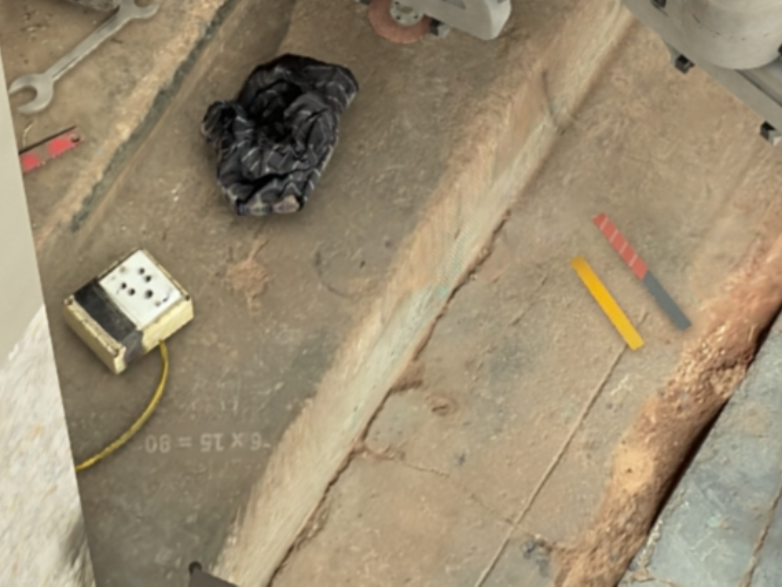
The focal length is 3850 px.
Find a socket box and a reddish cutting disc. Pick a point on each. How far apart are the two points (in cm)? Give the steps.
Socket box: at (136, 294), depth ≈ 336.2 cm
Reddish cutting disc: at (389, 29), depth ≈ 346.4 cm
Difference across the image ≈ 31.9 cm
Depth difference = 346.4 - 336.2 = 10.2 cm
Total distance = sqrt(difference across the image^2 + depth difference^2) = sqrt(31.9^2 + 10.2^2) = 33.5 cm
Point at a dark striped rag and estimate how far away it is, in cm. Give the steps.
Position in the image: (263, 129)
Opposite edges: (209, 105), (329, 157)
Size in pixels = sqrt((329 - 209)^2 + (157 - 105)^2) = 131 px
Actual size ≈ 11.9 cm
Depth = focal length * actual size / size in pixels = 3850 * 11.9 / 131 = 349.7 cm
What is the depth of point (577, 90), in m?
3.672
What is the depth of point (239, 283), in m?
3.418
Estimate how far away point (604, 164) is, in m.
3.646
